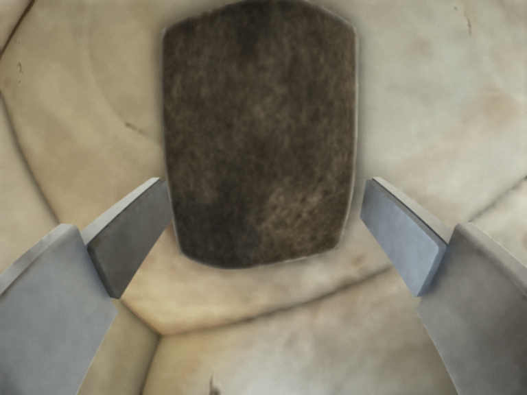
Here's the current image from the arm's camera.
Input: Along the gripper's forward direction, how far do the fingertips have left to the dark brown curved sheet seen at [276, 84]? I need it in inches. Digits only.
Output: 0.4
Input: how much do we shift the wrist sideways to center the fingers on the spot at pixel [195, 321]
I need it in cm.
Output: left by 6.0
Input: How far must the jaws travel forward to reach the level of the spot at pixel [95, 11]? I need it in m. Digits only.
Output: 0.035
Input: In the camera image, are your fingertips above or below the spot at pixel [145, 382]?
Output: above
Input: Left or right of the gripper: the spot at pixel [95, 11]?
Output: left
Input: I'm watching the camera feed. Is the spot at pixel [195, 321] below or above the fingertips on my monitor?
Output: below
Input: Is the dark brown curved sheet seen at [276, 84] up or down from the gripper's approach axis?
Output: up
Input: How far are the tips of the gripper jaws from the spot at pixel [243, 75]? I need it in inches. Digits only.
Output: 2.0
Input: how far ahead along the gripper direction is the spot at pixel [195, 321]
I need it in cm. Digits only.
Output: 3.3
